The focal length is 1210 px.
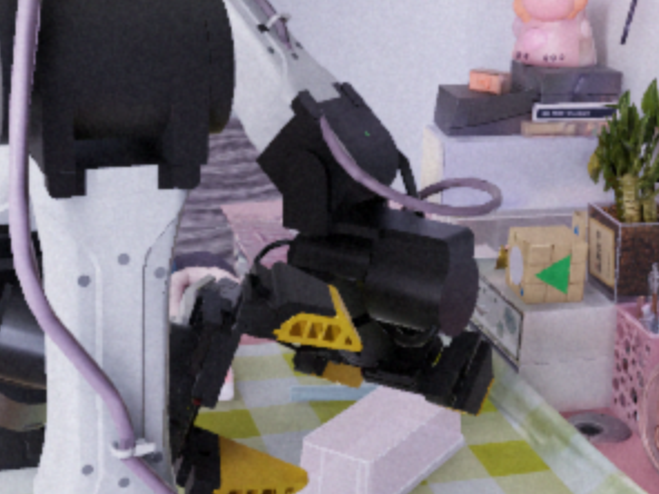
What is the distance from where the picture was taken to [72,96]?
472 mm

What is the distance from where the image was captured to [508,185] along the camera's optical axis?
1.141 metres

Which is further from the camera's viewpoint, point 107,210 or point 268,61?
point 268,61

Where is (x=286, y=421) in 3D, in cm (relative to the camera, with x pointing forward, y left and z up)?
(104.1, 3.7, -15.0)

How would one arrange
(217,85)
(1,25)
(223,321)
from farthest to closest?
(223,321)
(217,85)
(1,25)

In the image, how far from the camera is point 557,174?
1150mm

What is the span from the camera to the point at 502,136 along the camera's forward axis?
3.752ft

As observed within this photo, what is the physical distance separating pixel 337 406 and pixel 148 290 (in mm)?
569

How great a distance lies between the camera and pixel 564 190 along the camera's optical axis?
1.158 meters

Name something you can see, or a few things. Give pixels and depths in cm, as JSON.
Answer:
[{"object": "pink figurine", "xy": [571, 45], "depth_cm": 114.8}, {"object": "green plant", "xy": [633, 225], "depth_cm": 103.0}]

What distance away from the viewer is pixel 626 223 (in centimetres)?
106.1

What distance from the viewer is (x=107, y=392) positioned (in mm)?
516

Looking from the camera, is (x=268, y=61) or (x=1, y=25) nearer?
(x=1, y=25)

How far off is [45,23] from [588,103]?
77.5 centimetres

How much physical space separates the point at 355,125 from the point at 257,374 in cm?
38.7

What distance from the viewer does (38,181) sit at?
0.493 metres

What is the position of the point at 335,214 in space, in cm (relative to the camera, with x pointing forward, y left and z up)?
(82.5, -0.4, 2.2)

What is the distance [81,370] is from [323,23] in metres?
1.792
